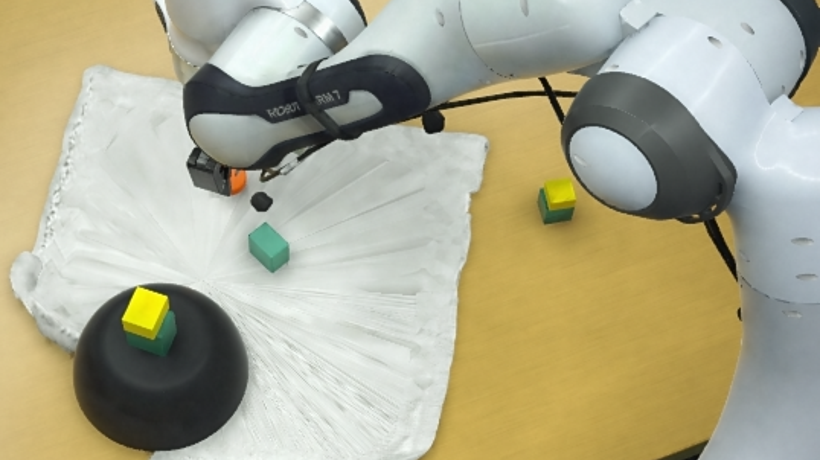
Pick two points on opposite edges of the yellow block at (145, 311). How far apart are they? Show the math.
Actual size ≈ 4.0 cm
Opposite edges: (136, 333), (155, 292)
Size in the image = sqrt((155 - 136)^2 + (333 - 292)^2) = 45 px
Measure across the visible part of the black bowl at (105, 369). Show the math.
Actual size ≈ 16.3 cm
Opposite edges: (73, 367), (248, 367)
Size in the image = 248 - 73 = 175 px
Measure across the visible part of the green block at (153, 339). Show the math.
Actual size ≈ 3.9 cm
Opposite edges: (137, 347), (176, 329)
Size in the image = sqrt((176 - 137)^2 + (347 - 329)^2) = 43 px
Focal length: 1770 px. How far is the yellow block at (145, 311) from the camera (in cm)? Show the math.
Depth = focal length * actual size / size in the image = 1770 * 4.0 / 45 = 157.3 cm
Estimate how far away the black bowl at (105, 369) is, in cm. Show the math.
Depth = focal length * actual size / size in the image = 1770 * 16.3 / 175 = 164.9 cm
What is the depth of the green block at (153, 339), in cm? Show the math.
Depth = focal length * actual size / size in the image = 1770 * 3.9 / 43 = 160.5 cm
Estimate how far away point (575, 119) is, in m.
1.17
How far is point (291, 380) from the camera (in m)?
1.69
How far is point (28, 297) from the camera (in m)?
1.72
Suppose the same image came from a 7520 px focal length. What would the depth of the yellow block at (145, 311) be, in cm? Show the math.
Depth = focal length * actual size / size in the image = 7520 * 4.0 / 45 = 668.4 cm
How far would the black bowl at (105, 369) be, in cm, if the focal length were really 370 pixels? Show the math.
Depth = focal length * actual size / size in the image = 370 * 16.3 / 175 = 34.5 cm
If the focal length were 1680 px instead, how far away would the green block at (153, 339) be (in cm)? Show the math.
Depth = focal length * actual size / size in the image = 1680 * 3.9 / 43 = 152.4 cm
